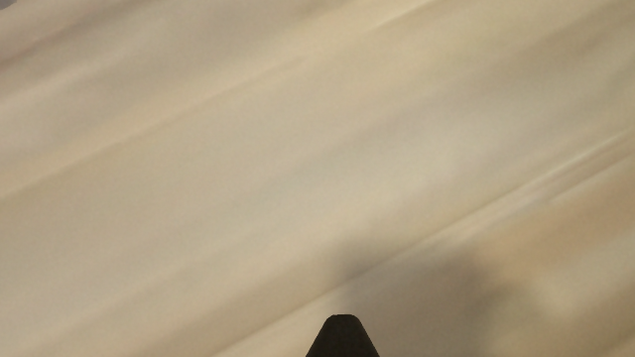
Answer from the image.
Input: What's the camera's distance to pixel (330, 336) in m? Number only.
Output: 0.100
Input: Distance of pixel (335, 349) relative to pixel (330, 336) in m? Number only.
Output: 0.005
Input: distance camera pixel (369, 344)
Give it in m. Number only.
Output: 0.097
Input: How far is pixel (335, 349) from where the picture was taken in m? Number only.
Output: 0.095
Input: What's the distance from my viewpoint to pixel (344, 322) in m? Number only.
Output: 0.105
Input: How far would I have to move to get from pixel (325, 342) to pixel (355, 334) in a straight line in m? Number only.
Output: 0.005
